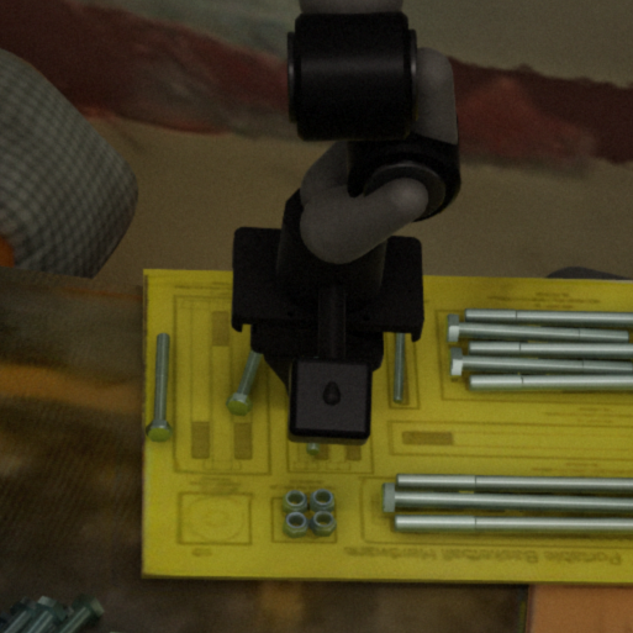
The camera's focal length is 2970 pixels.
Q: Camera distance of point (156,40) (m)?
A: 2.91
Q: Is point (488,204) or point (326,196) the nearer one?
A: point (326,196)
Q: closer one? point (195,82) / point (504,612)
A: point (504,612)
